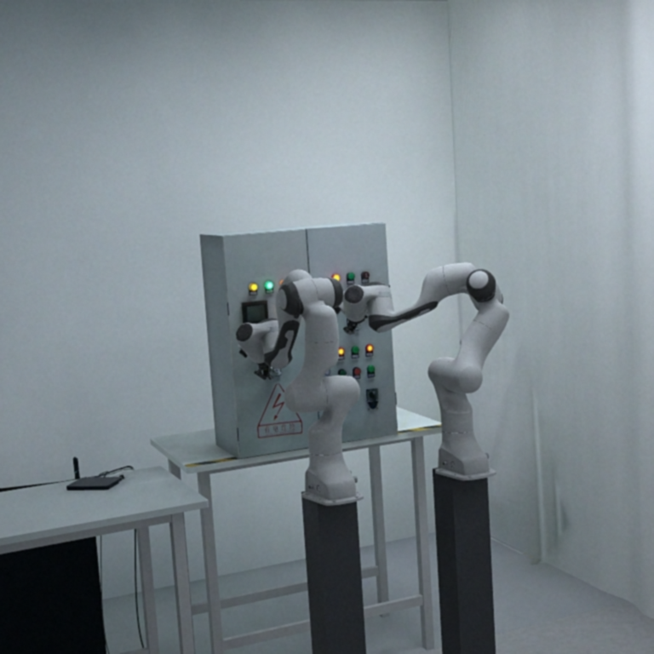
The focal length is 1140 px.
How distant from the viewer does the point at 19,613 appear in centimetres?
435.8

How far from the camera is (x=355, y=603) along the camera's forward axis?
378.6cm

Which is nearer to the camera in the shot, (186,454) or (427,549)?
(186,454)

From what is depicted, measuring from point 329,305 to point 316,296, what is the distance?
6.6 centimetres

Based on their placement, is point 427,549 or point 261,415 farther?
point 427,549

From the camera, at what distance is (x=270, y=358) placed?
156.74 inches

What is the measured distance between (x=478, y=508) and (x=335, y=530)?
1.766 ft

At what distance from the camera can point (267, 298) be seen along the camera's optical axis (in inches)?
169.18

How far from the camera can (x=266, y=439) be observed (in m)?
4.349

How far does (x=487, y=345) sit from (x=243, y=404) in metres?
0.975

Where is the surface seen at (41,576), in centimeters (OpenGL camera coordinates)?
(-109.9, -95.8, -437.9)

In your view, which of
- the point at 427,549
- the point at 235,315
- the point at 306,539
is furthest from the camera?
the point at 427,549

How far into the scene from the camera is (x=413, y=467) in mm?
4768

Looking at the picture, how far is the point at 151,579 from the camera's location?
4414mm

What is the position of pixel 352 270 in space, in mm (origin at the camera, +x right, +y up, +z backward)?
(98, 220, -4424)

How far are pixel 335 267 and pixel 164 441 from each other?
1047mm

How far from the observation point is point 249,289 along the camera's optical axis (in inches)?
167.87
